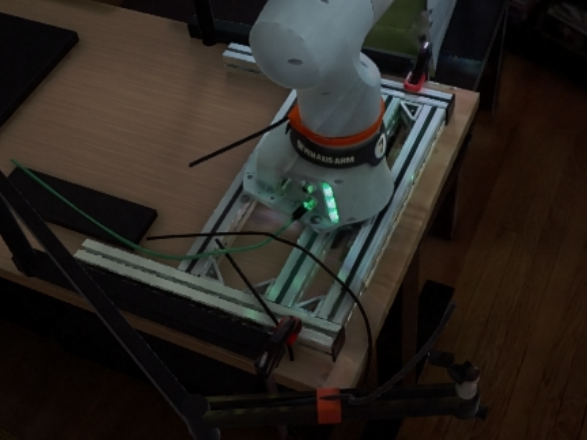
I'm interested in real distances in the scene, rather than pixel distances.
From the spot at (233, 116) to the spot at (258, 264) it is 0.3m.
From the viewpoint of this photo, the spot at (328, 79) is 0.9m away.
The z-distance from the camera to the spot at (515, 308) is 2.0m.
